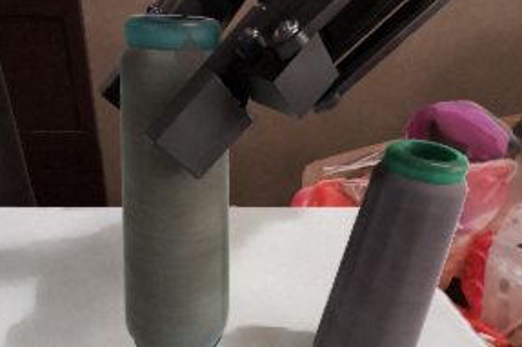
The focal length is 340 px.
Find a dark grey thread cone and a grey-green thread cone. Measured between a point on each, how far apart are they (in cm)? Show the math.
Dark grey thread cone: pixel (430, 175), depth ≈ 9.6 cm
Grey-green thread cone: pixel (182, 320), depth ≈ 10.4 cm
Gap across the image ≈ 8.4 cm
Depth gap = 10.4 - 9.6 = 0.8 cm
Total distance = sqrt(gap across the image^2 + depth gap^2) = sqrt(8.4^2 + 0.8^2) = 8.4 cm
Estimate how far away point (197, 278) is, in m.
0.099
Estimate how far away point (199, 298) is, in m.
0.103
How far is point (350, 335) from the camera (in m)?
0.126
